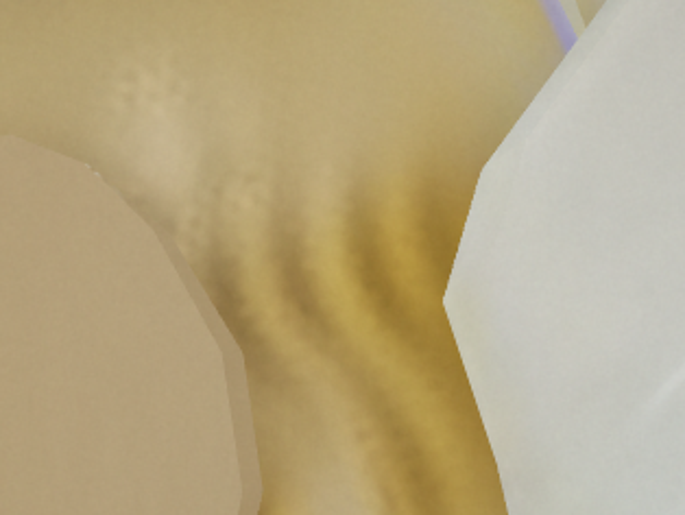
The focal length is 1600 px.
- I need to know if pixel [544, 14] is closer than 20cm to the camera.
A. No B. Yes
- B.
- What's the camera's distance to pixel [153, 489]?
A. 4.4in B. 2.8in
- A.
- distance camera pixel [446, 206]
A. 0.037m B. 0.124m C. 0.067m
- B.
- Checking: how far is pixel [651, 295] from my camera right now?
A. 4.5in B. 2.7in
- A.
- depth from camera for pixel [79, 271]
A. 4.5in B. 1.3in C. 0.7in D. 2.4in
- A.
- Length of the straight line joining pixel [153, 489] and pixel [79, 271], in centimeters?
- 1.7cm
